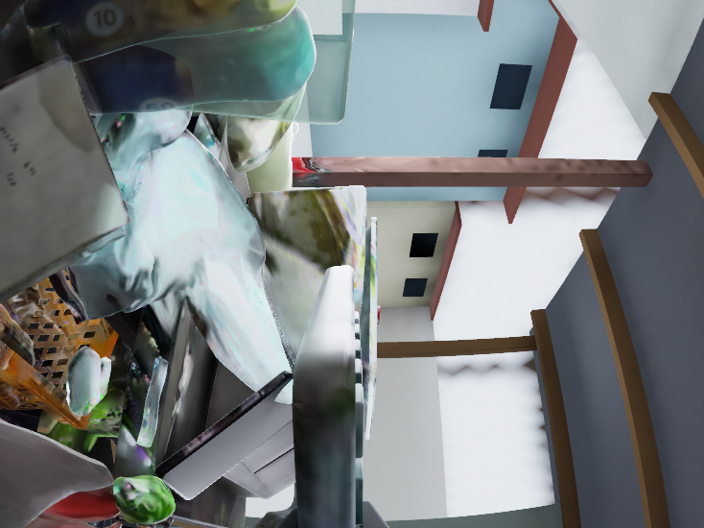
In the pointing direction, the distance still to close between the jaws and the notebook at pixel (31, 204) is 16.5cm.
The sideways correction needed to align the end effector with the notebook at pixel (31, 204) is 21.2cm left.
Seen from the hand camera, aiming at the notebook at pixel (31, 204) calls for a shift up.
